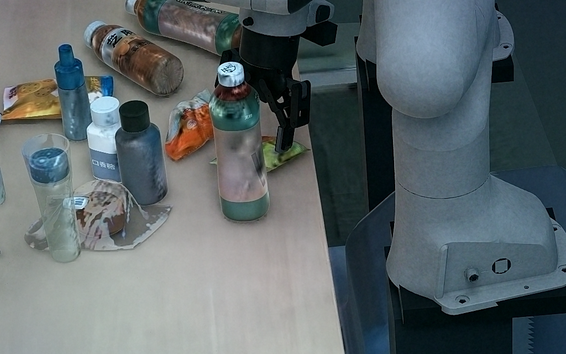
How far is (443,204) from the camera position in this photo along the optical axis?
2.061 meters

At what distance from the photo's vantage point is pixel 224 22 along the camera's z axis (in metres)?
2.592

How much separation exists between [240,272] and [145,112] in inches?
9.51

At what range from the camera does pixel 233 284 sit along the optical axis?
2.211 metres

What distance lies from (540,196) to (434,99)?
0.655 m

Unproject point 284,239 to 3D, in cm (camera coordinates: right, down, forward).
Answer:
(0.2, 7.9, 227.5)

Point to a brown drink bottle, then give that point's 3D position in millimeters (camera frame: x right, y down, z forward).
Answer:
(115,53), at (-239, -175, 2579)

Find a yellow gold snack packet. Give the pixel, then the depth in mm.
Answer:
(26,99), 2538 mm

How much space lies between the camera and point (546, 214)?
2.143 meters

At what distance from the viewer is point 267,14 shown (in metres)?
2.265

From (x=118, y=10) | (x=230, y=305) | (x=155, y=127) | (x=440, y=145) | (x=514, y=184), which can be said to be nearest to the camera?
(x=440, y=145)

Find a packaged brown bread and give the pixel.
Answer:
(120, 215)

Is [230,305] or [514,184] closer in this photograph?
[230,305]

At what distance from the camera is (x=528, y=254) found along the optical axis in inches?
83.06

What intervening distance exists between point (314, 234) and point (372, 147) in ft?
1.169

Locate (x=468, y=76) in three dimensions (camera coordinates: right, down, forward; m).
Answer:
(0.196, -0.106, 1.903)

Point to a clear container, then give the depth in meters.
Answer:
(63, 243), 2.250 meters

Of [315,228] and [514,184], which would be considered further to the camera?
[514,184]

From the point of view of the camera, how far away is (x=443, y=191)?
2.050 meters

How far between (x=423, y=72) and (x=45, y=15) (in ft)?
3.411

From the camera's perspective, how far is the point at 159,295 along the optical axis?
2.206 metres

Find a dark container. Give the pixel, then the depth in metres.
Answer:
(132, 162), 2.312 metres
